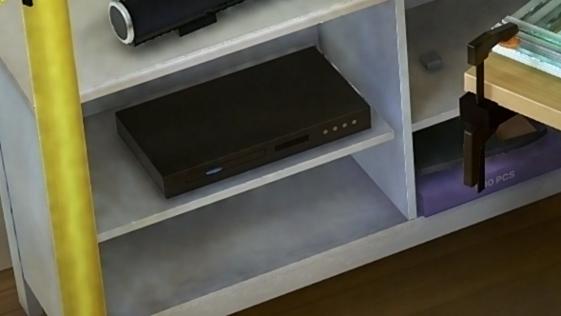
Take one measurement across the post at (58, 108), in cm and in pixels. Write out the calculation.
True span: about 6.0 cm
Endpoints: (36, 112), (80, 106)
Span in the image = sqrt((80 - 36)^2 + (112 - 106)^2) = 44 px
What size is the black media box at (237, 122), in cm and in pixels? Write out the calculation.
True span: about 36.9 cm
Endpoints: (135, 157), (350, 85)
Span in the image = sqrt((350 - 135)^2 + (157 - 85)^2) = 227 px
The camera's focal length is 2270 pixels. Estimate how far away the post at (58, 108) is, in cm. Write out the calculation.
Distance from the camera = focal length * true span / span in the image = 2270 * 6.0 / 44 = 309.5 cm
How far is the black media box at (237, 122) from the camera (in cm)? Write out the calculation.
Distance from the camera = focal length * true span / span in the image = 2270 * 36.9 / 227 = 369.0 cm
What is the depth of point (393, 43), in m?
3.567
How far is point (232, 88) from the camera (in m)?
3.687
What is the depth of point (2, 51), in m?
3.391
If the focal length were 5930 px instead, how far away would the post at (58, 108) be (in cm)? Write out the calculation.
Distance from the camera = focal length * true span / span in the image = 5930 * 6.0 / 44 = 808.6 cm
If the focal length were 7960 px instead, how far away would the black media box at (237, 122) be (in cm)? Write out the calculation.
Distance from the camera = focal length * true span / span in the image = 7960 * 36.9 / 227 = 1293.9 cm
